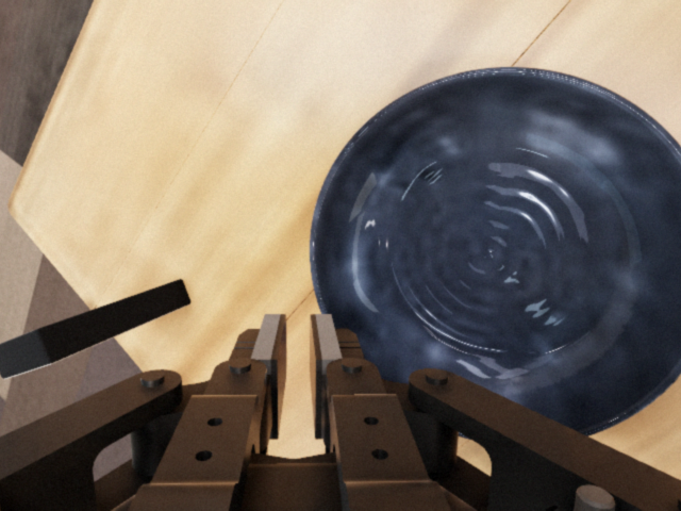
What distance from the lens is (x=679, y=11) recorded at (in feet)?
0.814

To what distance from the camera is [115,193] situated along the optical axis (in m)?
0.416

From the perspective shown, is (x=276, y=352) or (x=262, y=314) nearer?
(x=276, y=352)

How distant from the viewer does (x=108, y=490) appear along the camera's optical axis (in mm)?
96

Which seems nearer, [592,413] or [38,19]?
[592,413]

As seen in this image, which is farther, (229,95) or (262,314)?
(262,314)

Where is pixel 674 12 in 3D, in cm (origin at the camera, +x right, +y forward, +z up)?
(16.8, 24.9, 12.3)

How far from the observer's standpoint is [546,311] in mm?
290

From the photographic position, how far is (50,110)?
0.428 meters

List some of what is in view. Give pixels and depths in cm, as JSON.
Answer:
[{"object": "eraser", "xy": [126, 316], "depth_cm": 34.3}]

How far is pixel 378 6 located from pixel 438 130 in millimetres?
93

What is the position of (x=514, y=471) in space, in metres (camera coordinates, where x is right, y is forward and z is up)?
(0.031, 0.086, -0.038)

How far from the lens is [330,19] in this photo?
1.032ft

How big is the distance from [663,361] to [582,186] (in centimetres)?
9.7

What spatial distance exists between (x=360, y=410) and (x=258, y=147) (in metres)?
0.298

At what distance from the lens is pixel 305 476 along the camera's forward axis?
0.246 ft

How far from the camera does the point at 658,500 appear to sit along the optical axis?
0.071m

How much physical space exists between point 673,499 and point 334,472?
0.049 meters
